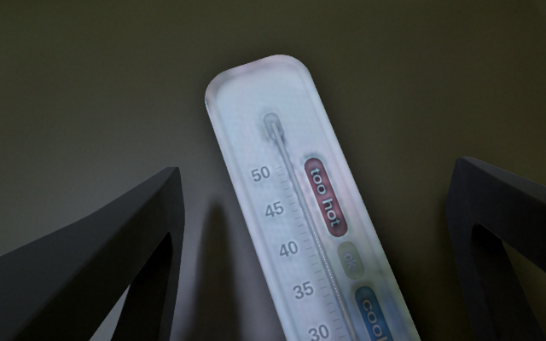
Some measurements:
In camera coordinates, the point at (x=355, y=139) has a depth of 5.7in.
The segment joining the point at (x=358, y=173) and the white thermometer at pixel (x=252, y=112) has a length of 1.3in.
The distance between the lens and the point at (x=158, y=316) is 3.7in.
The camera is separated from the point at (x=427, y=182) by 5.5in.
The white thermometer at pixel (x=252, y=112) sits 5.4in from the camera.
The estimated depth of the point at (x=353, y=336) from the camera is 4.7in.
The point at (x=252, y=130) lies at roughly 5.3in from the camera.
